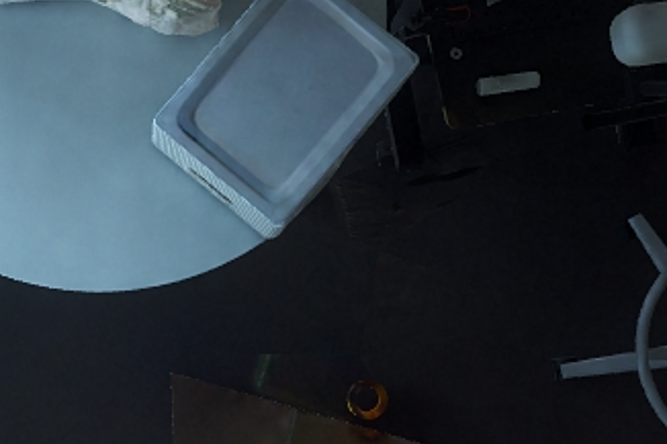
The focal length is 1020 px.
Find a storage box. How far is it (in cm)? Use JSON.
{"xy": [267, 66], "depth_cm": 162.9}
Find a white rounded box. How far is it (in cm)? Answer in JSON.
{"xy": [645, 31], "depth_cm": 171.1}
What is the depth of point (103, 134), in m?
1.773
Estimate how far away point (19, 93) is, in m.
1.780
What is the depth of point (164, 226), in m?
1.757
